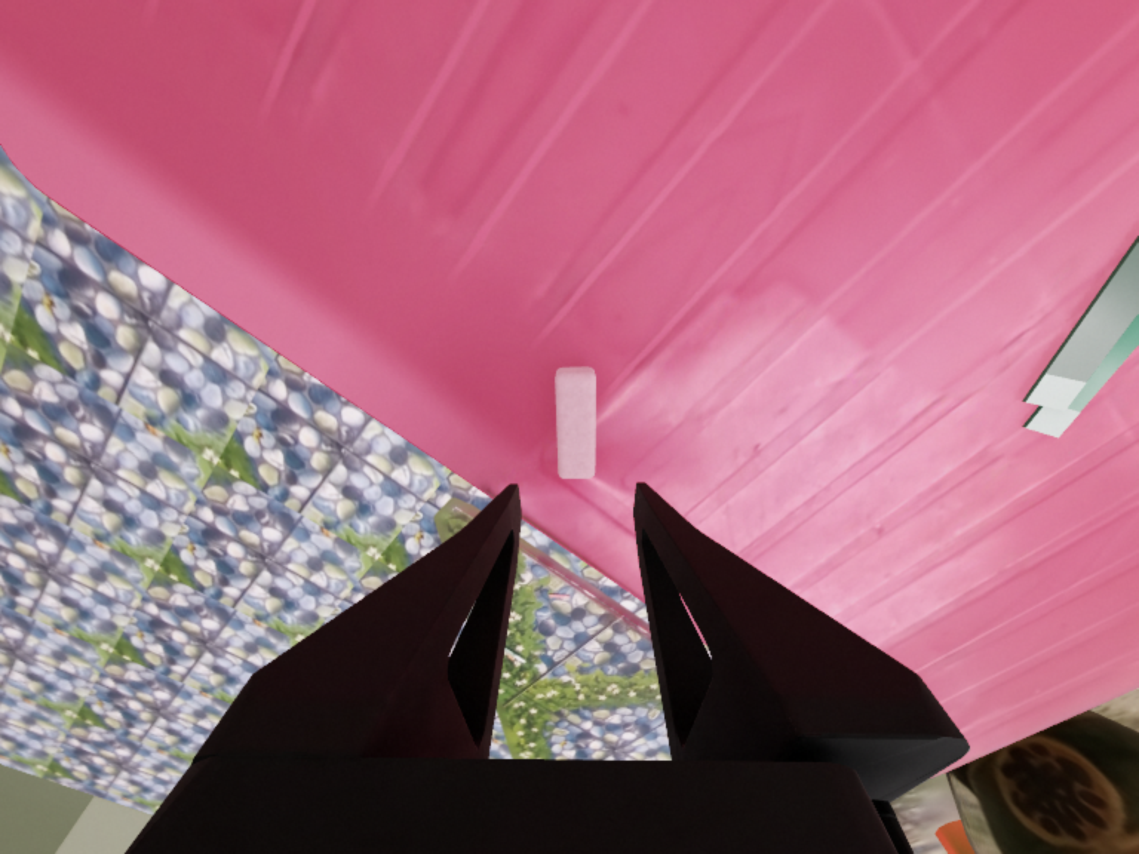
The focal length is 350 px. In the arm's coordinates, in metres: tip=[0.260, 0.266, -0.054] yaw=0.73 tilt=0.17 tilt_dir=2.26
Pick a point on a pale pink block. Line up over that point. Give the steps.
Pale pink block: at (577, 401)
Going straight down, the gripper lands at: (576, 448)
Error right in the image ≈ 0.000 m
Error up in the image ≈ 0.021 m
Image right, in the arm's axes = (cos(yaw), sin(yaw)) = (cos(0.73), sin(0.73)) = (0.745, 0.667)
Image up, in the arm's axes = (-sin(yaw), cos(yaw)) = (-0.667, 0.745)
Move = error right × image right + error up × image up = 0.000 × (0.745, 0.667) + 0.021 × (-0.667, 0.745) = (-0.014, 0.016) m
New position = tip + move = (0.260, 0.266) + (-0.014, 0.016) = (0.246, 0.282) m
Length of the move = √((-0.014)² + 0.016²) = 0.021 m
Already lined up (within 0.02 m)? 0.021 ≥ 0.02, so no
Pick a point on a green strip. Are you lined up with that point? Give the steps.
Green strip: at (1049, 420)
Going straight down, the gripper lands at: (576, 448)
Error right in the image ≈ 0.216 m
Error up in the image ≈ 0.006 m
Image right, in the arm's axes = (cos(yaw), sin(yaw)) = (cos(0.73), sin(0.73)) = (0.745, 0.667)
Image up, in the arm's axes = (-sin(yaw), cos(yaw)) = (-0.667, 0.745)
Move = error right × image right + error up × image up = 0.216 × (0.745, 0.667) + 0.006 × (-0.667, 0.745) = (0.157, 0.149) m
New position = tip + move = (0.260, 0.266) + (0.157, 0.149) = (0.417, 0.415) m
Length of the move = √(0.157² + 0.149²) = 0.216 m
Lined up (within 0.02 m)? 0.216 ≥ 0.02, so no
